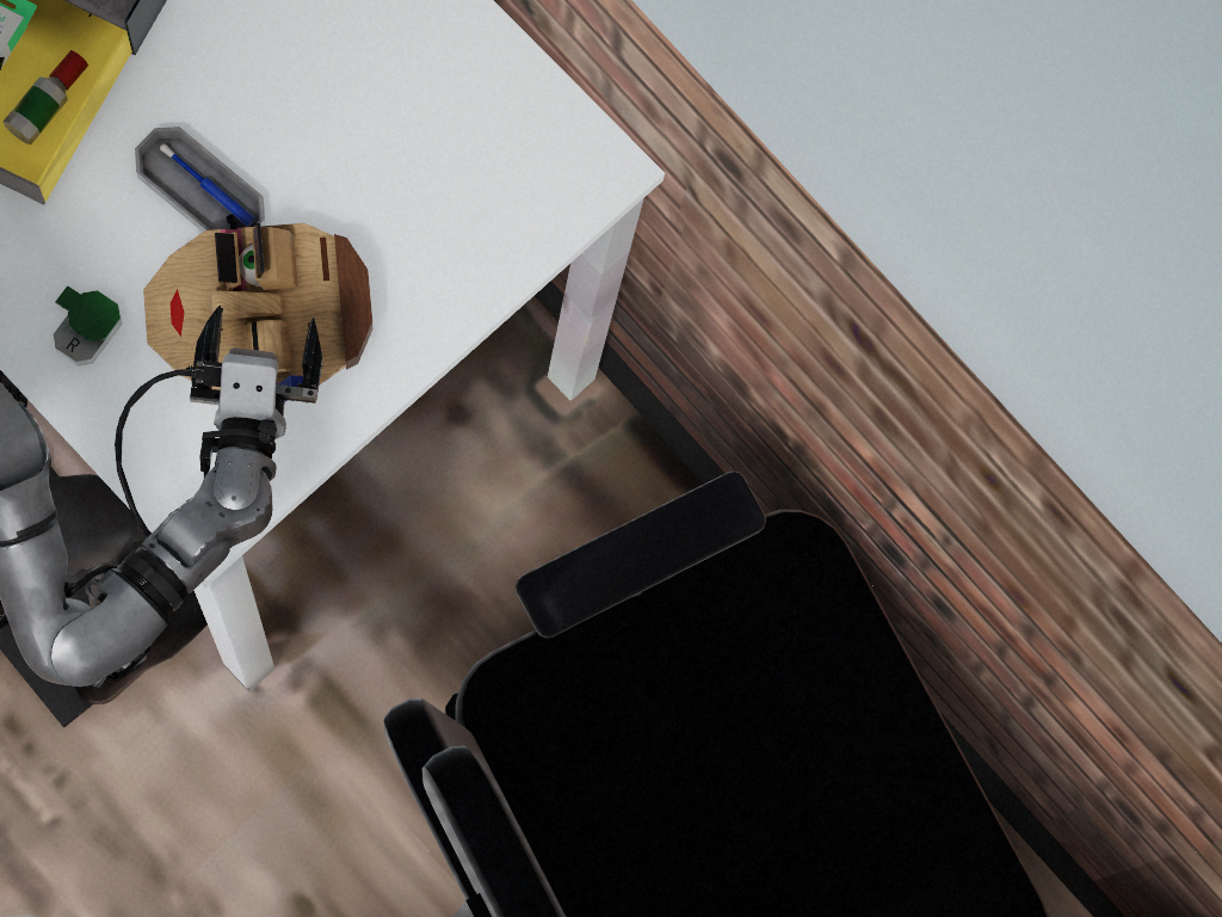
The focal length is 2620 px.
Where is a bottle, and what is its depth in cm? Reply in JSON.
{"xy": [32, 114], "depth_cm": 251.9}
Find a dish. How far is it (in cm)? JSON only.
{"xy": [207, 205], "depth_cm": 254.6}
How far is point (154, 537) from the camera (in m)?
2.265
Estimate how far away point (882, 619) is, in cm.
281.8
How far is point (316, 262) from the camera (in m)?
2.503
